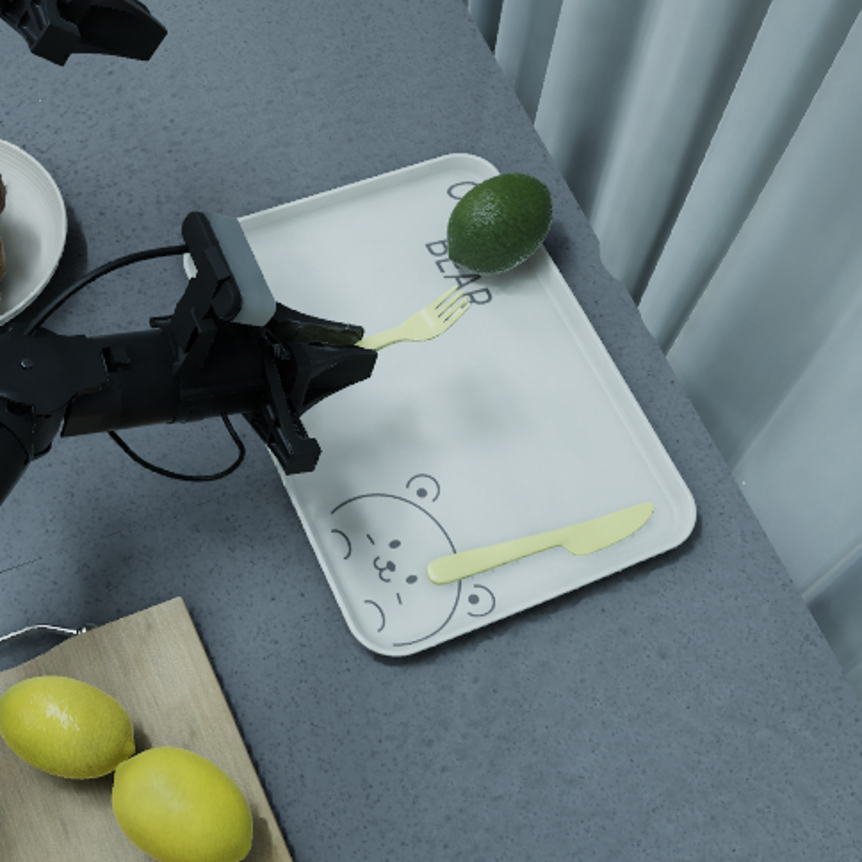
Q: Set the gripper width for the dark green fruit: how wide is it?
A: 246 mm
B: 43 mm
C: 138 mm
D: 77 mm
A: D
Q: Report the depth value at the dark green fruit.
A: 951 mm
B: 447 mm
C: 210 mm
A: A
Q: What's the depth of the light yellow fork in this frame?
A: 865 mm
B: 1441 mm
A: A
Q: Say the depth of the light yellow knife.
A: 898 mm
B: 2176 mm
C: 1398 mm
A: A
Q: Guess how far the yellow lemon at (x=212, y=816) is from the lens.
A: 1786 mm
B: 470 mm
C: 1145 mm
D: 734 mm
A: D
